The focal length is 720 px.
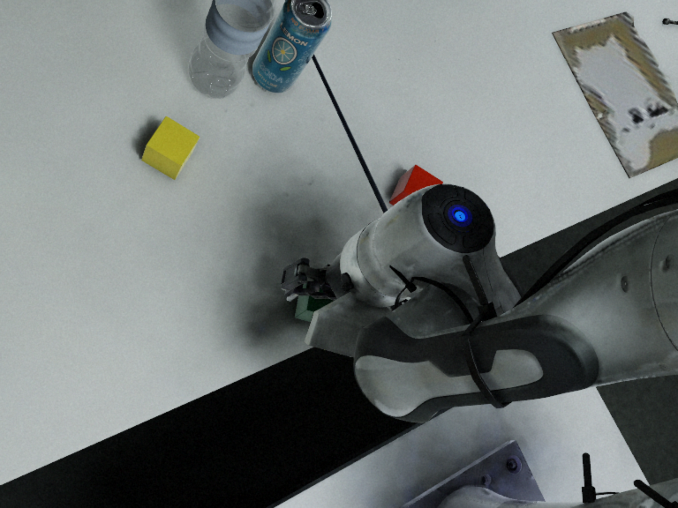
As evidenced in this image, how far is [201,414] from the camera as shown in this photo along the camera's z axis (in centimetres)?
159.7

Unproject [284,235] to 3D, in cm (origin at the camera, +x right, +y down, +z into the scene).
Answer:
(-7.4, -2.5, 98.4)

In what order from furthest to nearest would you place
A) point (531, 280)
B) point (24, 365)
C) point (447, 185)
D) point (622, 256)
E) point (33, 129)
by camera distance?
point (531, 280), point (33, 129), point (24, 365), point (447, 185), point (622, 256)

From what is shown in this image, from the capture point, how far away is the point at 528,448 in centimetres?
101.5

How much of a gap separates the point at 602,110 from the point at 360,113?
48.0 centimetres

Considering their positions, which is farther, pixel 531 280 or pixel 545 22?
pixel 531 280

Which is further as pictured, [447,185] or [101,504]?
[101,504]

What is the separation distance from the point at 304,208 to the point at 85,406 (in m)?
0.38

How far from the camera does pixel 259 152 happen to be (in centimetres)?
100.7

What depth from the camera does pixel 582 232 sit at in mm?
2174

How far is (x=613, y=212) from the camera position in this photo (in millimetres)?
2247

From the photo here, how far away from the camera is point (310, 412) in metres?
1.69

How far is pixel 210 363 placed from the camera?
896 millimetres

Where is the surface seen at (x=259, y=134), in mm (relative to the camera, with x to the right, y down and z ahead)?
(-112, -168, 1015)

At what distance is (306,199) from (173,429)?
782 mm

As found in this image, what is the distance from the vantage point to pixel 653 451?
6.685ft

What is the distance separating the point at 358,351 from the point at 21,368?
0.41m
